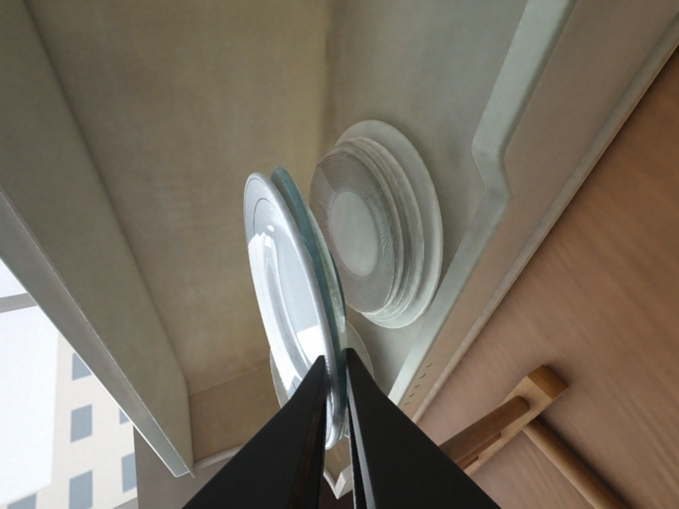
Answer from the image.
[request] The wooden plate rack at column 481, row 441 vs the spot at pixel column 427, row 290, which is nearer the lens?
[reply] The wooden plate rack at column 481, row 441 is nearer the lens.
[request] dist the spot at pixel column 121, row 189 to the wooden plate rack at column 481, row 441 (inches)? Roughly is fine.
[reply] Approximately 14 in.
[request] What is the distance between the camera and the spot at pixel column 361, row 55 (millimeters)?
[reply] The depth is 254 mm.
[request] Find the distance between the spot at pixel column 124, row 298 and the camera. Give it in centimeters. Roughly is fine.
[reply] Looks like 25 cm.
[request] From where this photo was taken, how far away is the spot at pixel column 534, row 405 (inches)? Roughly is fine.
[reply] Depth: 6 in.
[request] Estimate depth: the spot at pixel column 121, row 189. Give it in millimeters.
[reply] It's about 268 mm away.
